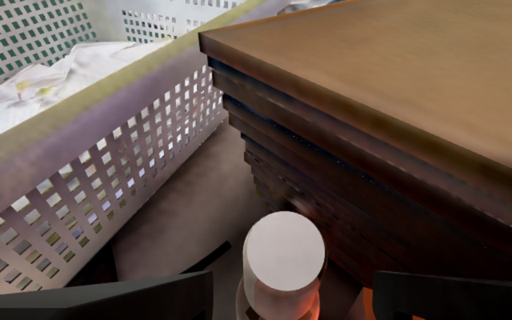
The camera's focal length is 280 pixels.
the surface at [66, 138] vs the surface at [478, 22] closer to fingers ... the surface at [66, 138]
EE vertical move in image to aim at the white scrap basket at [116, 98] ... up
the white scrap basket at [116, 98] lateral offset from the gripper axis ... left by 7.0 cm
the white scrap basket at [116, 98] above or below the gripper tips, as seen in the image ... above
